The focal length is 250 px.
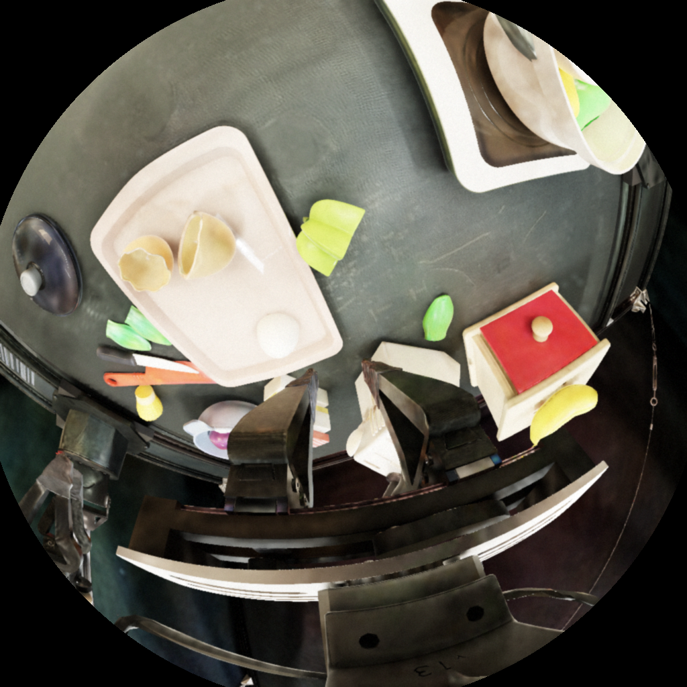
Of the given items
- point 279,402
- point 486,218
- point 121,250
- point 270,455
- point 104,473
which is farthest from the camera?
point 104,473

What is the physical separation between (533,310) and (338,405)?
0.284 metres

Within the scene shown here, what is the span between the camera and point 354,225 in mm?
131

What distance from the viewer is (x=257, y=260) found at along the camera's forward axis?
0.171 metres

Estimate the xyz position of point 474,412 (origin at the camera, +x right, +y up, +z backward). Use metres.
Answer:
(0.043, -0.023, -0.072)

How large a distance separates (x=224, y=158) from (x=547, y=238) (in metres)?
0.296

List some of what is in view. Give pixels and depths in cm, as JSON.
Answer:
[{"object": "yellow banana", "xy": [551, 418], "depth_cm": 18.3}, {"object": "dark round lid", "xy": [66, 300], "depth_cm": 13.0}, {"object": "white egg", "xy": [274, 329], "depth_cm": 20.0}, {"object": "wooden box", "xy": [521, 347], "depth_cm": 21.6}, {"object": "toy paring knife", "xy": [115, 357], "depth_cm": 19.6}]

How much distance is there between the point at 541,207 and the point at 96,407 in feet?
1.955

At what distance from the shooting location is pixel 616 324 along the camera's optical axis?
12.24 inches

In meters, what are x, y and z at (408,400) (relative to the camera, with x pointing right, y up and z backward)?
(0.023, -0.020, -0.086)

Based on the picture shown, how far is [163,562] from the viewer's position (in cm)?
2.9

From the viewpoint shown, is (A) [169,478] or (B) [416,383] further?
(A) [169,478]

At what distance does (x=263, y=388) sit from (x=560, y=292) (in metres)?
0.417

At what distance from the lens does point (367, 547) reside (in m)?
0.063

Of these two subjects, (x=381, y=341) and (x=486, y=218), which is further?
(x=381, y=341)

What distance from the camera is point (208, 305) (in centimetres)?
19.1

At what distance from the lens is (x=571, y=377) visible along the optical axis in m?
0.181

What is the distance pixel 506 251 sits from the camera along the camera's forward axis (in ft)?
0.642
